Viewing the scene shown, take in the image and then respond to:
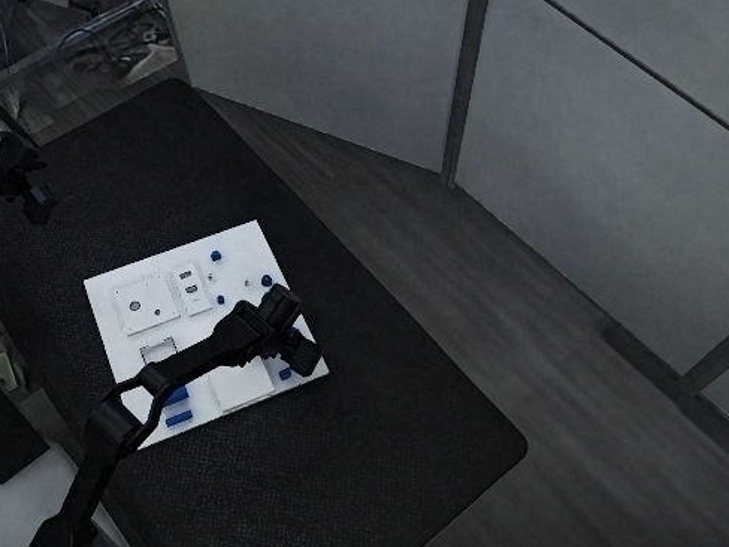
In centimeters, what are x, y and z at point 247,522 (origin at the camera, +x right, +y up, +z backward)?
(-20.5, -43.3, -137.8)

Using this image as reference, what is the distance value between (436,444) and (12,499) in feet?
3.540

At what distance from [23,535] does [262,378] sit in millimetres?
812

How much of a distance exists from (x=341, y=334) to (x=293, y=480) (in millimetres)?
304

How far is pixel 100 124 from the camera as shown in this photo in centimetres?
179.7

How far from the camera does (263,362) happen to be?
1.523 m

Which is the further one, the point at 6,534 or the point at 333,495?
the point at 6,534

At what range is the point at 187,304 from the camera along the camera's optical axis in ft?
5.131

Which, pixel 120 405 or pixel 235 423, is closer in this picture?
pixel 120 405

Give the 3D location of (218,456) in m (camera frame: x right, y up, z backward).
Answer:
(-0.265, -0.333, -1.431)

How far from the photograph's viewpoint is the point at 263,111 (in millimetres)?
2756

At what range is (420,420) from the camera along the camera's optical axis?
1496 mm

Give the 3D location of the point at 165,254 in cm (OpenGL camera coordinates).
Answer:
(-41.9, 3.9, -162.7)

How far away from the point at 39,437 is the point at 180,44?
4.580ft

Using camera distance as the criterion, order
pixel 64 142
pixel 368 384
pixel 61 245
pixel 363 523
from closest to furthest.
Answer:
pixel 363 523, pixel 368 384, pixel 61 245, pixel 64 142

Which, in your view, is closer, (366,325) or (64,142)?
(366,325)

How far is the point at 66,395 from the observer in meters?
1.486

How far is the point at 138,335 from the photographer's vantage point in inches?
60.27

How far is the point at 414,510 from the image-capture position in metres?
1.413

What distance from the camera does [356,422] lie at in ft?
4.871

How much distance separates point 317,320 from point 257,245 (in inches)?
8.40

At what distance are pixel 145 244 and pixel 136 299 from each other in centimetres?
14.2

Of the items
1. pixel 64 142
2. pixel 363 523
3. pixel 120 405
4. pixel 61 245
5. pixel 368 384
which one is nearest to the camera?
pixel 120 405
